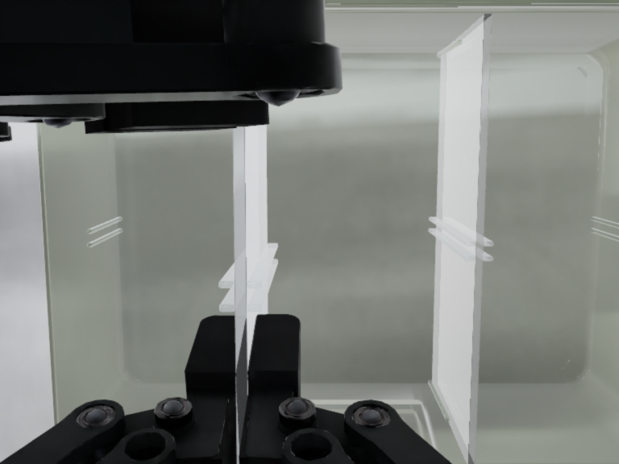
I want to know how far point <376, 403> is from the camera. The depth is 9.1 cm.
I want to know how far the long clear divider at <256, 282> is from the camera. The depth is 9.8 cm.
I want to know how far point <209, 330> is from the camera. The depth is 11.0 cm.
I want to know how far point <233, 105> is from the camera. The depth is 7.4 cm.
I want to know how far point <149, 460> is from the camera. The depth is 8.0 cm.
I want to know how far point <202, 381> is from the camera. The depth is 9.9 cm.
